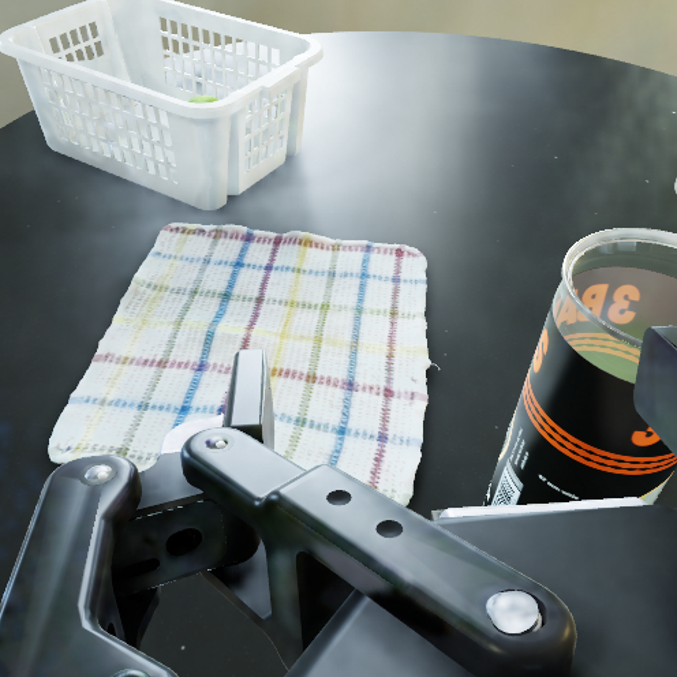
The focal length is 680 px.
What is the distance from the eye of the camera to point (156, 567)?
10.9cm

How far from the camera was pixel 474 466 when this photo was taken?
1.512 feet

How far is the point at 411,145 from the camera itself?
0.782 metres

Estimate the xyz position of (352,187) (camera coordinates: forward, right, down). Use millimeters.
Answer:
(712, 15, -156)

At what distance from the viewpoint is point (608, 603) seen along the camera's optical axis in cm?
8.1

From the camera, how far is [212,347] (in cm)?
52.4

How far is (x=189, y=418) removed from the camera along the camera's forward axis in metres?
0.474

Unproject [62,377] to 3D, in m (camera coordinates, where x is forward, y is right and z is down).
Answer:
(0.504, -0.206, 0.029)

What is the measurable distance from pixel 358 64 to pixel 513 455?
753 mm

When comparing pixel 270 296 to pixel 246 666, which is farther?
pixel 270 296

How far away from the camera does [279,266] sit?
603mm

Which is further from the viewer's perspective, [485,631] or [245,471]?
[245,471]

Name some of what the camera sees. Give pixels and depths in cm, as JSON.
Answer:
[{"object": "white plastic basket", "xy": [198, 168], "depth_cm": 63.4}]

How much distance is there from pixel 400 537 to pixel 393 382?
427 millimetres

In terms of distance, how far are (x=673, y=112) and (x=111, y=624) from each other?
952 mm

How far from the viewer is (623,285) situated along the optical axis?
0.307m

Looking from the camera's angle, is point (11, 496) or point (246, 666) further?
point (11, 496)

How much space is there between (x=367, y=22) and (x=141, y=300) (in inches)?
39.73
